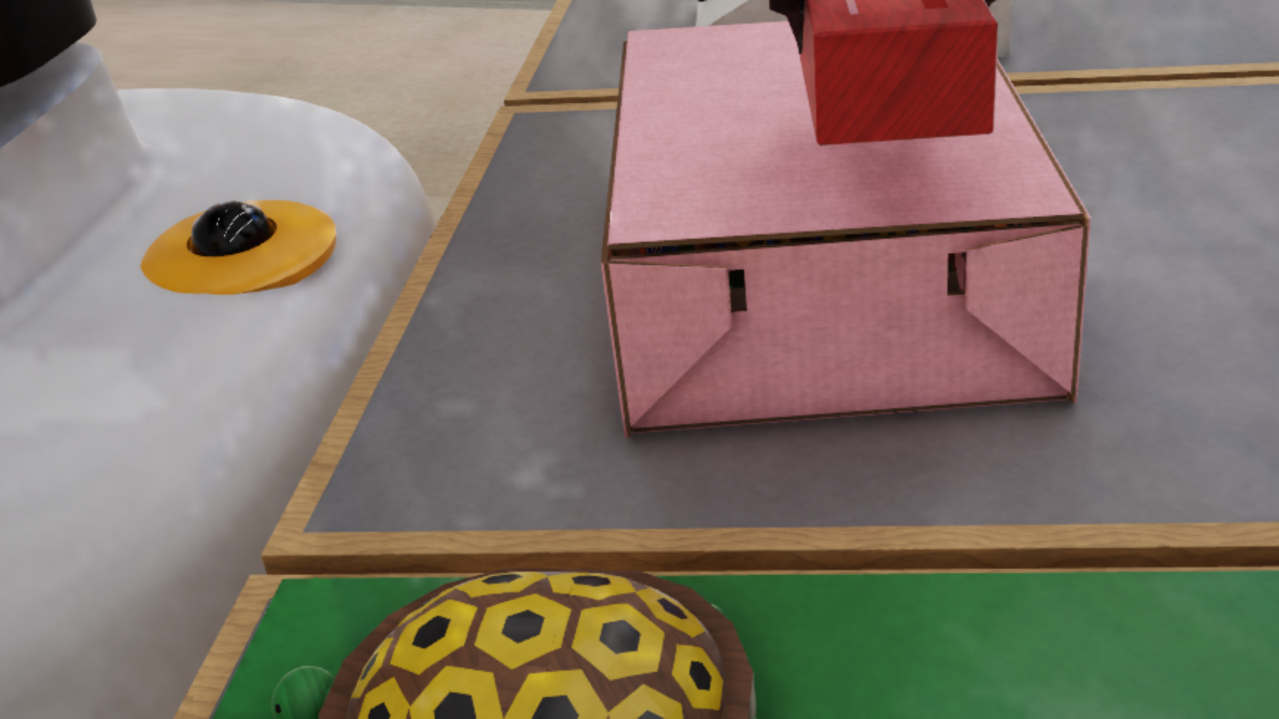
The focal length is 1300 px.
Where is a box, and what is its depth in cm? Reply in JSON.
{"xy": [977, 345], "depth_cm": 51.5}
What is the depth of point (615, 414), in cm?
54.3
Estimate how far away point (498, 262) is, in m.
0.662
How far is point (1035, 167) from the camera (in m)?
0.523
